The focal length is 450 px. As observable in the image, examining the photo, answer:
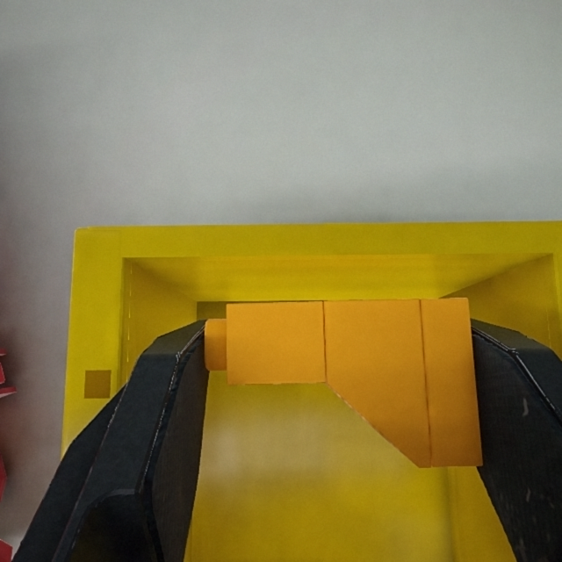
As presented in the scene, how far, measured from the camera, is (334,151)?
187 millimetres

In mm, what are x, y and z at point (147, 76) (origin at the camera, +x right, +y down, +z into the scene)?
(-56, -86, 193)

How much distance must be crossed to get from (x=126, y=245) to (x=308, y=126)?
112 millimetres

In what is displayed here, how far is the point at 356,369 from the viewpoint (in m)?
0.084

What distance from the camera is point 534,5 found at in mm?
196

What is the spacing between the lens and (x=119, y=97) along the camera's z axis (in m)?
0.191

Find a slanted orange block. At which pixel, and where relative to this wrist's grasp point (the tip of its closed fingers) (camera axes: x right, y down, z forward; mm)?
[396,353], offset (10, 3, -21)

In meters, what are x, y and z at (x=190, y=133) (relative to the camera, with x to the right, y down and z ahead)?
(-0.038, -0.061, 0.189)

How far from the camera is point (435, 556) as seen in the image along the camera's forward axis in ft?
0.523

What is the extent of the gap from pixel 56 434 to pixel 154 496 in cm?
13.7

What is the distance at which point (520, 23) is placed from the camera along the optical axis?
0.640 ft

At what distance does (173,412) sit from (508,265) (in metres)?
0.092

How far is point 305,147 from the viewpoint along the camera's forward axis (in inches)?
7.37

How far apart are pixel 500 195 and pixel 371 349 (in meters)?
0.131

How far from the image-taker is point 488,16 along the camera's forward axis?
0.196 m

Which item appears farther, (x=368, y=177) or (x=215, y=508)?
(x=368, y=177)

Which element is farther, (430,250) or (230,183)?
(230,183)
